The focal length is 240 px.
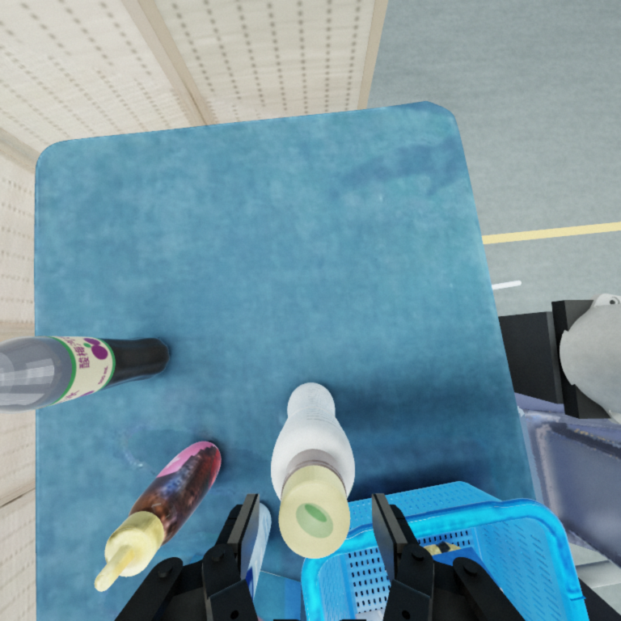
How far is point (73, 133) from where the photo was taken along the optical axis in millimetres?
626

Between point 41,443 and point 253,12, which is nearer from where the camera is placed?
point 41,443

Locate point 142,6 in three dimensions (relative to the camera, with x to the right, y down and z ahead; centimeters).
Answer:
(-30.4, -55.2, 42.9)

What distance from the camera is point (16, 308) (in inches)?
26.44

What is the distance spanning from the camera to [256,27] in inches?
19.05

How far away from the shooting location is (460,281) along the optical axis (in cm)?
37.4

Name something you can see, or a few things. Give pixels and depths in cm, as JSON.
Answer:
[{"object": "brown syrup bottle", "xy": [169, 499], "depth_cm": 23.3}, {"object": "soda bottle", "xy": [56, 369], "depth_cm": 19.3}, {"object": "white drink bottle", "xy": [310, 409], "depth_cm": 22.9}]

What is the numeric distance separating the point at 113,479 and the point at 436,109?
773 millimetres

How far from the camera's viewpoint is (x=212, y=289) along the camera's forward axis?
0.370 meters

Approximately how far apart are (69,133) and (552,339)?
116.0 centimetres

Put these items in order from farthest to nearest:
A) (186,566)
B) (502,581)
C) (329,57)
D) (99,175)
1. (329,57)
2. (99,175)
3. (502,581)
4. (186,566)

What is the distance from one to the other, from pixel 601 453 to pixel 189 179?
0.814m

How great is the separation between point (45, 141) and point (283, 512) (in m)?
1.019

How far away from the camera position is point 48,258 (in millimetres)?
374

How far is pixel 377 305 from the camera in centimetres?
36.9

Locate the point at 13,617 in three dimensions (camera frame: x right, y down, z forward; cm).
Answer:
(-84.3, 87.0, 67.1)

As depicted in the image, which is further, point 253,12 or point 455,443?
point 253,12

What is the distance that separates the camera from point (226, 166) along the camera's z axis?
1.288ft
